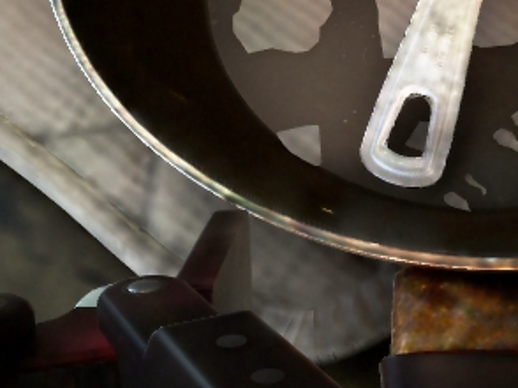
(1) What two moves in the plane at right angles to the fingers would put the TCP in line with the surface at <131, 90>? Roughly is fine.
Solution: Left: 0.07 m, up: 0.02 m.
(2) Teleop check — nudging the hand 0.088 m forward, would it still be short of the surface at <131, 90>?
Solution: No.
